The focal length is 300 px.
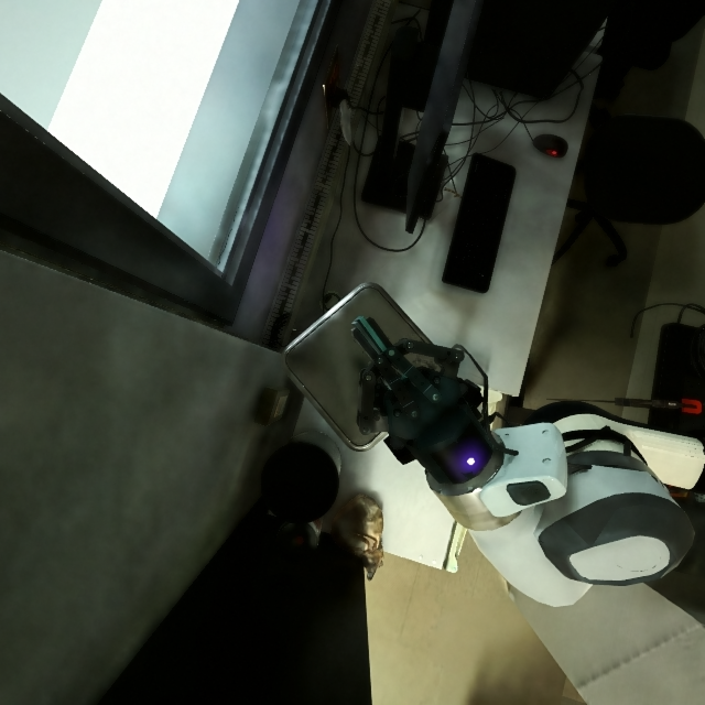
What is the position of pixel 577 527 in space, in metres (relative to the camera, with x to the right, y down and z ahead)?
(0.188, 0.145, 0.247)

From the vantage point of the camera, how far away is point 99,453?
0.233 m

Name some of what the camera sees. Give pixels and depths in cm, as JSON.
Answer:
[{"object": "computer mouse", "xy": [543, 141], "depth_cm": 98.1}, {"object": "black keyboard", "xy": [480, 248], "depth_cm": 95.4}, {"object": "crumpled brown bag", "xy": [348, 530], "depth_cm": 70.7}, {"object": "mini fridge", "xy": [449, 561], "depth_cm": 76.0}, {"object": "computer monitor", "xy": [431, 69], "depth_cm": 62.0}, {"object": "black chair", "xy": [651, 177], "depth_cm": 123.9}]

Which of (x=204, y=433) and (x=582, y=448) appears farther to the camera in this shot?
(x=204, y=433)

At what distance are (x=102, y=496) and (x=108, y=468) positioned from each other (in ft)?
0.084

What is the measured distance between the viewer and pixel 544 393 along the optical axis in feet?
5.329

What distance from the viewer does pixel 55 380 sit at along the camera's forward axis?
0.182 metres

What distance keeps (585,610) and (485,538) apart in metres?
1.360

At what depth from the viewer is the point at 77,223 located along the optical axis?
25.6cm

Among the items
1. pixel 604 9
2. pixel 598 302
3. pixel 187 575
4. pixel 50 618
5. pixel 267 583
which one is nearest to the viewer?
pixel 50 618

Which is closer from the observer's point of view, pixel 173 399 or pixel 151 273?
pixel 173 399

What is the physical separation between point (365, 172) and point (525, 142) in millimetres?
560

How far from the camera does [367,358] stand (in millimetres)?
447

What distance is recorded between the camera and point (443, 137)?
0.477 m

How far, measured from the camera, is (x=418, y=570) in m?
1.544

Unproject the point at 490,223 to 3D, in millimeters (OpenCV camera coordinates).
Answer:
(447, -419, 960)

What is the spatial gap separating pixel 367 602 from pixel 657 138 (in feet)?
8.269

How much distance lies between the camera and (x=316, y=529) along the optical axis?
25.43 inches
